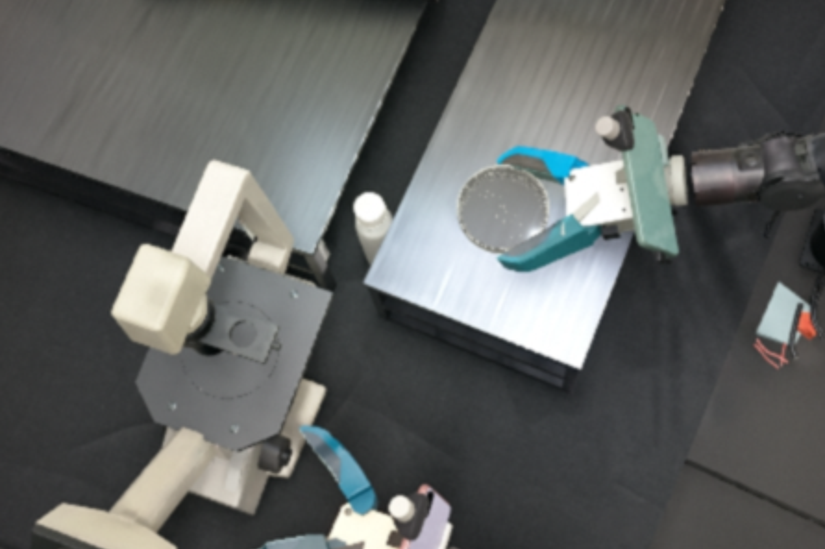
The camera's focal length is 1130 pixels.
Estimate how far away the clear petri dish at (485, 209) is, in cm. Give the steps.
Physical size ~ 10.1 cm
Opposite edges: (462, 229), (541, 183)
Apparent size = sqrt((541 - 462)**2 + (229 - 183)**2) = 91 px
Distance = focal length * physical size / apparent size = 1130 * 10.1 / 91 = 125.4 cm
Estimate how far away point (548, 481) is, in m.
1.343
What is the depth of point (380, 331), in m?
1.425
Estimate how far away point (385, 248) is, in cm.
130.3
